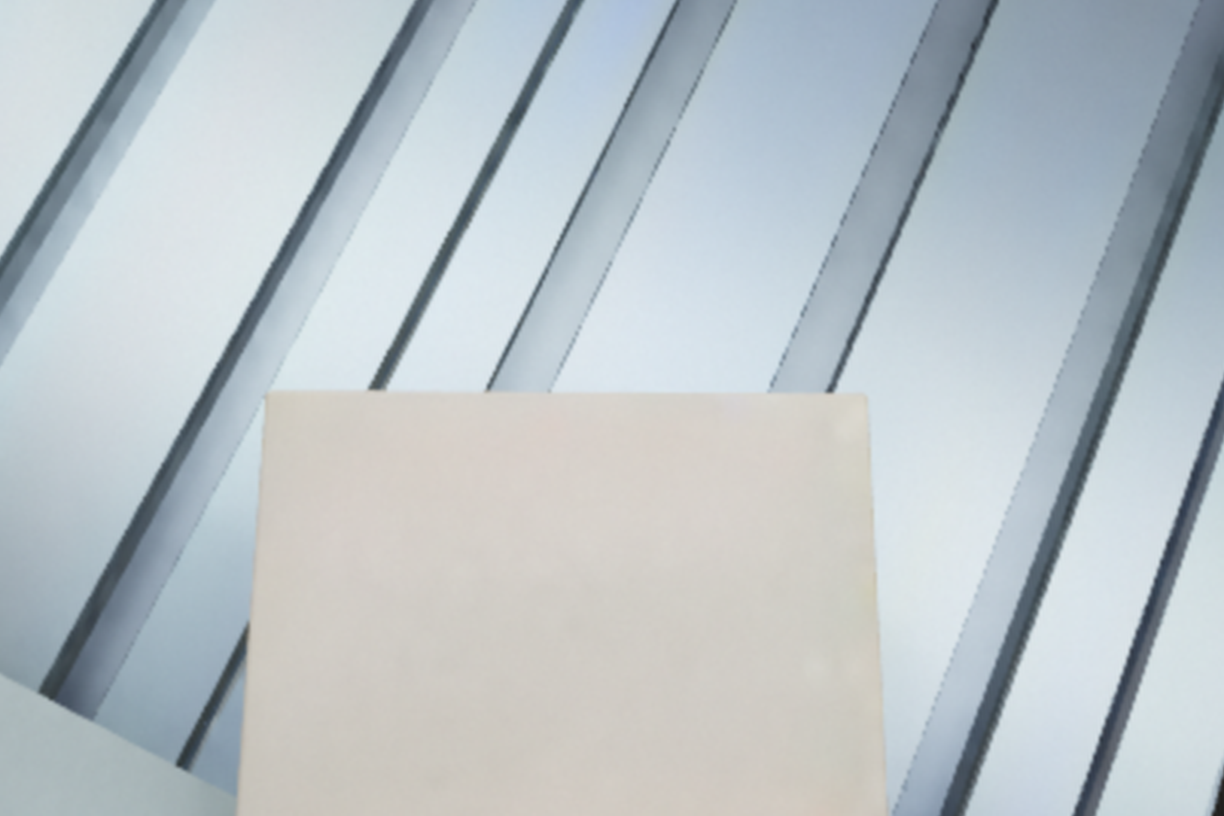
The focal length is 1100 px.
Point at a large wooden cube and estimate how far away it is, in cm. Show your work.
Position in the image: (497, 607)
Edges: (244, 710), (882, 715)
Apparent size = √((882 − 244)² + (715 − 710)²) = 638 px
Real size ≈ 5.9 cm
Depth = focal length × real size / apparent size = 1100 × 5.9 / 638 = 10.2 cm
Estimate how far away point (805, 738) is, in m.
0.10
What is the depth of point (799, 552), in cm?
10.4
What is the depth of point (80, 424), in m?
0.17
